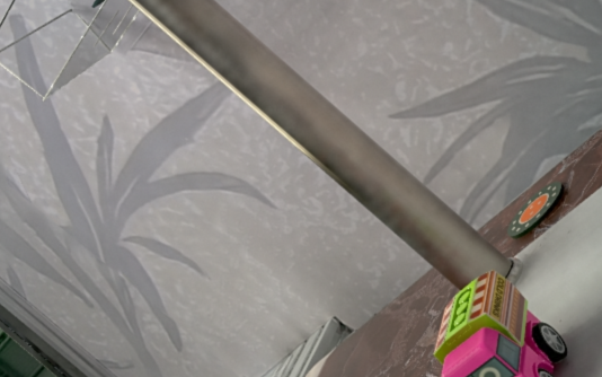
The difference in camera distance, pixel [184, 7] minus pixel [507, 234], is -11 inches.
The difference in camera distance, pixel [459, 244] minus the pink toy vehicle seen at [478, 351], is 4 inches.
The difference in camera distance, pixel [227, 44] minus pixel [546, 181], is -13 inches.
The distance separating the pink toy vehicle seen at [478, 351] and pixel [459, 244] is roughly 4 inches.
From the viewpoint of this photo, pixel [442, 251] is 14 inches away.
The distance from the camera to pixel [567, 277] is 13 inches.
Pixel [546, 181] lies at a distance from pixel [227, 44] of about 15 inches.
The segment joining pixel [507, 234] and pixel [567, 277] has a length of 13 inches.
